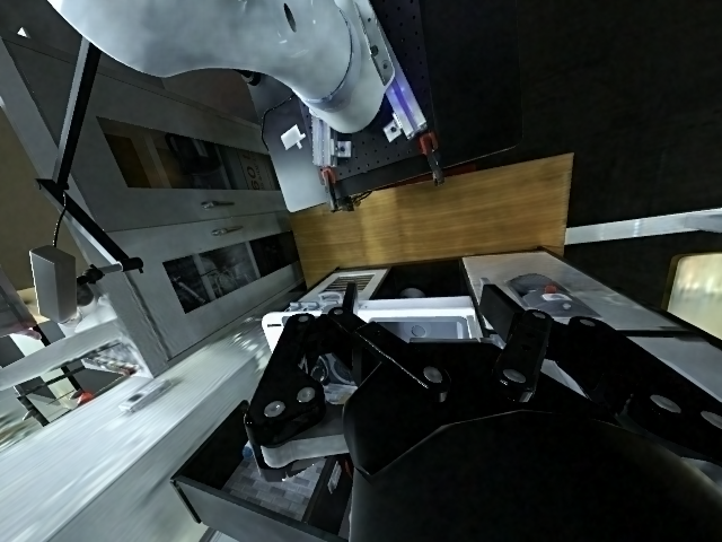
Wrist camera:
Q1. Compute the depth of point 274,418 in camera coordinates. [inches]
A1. Approx. 2.5 inches

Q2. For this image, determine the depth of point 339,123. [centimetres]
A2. Approx. 43.7 centimetres

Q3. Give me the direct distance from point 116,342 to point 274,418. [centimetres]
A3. Approx. 93.7 centimetres

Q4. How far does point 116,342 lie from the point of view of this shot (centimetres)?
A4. Approx. 65.4 centimetres

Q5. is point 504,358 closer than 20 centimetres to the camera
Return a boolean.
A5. True

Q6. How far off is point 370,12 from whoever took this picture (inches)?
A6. Approx. 15.3 inches

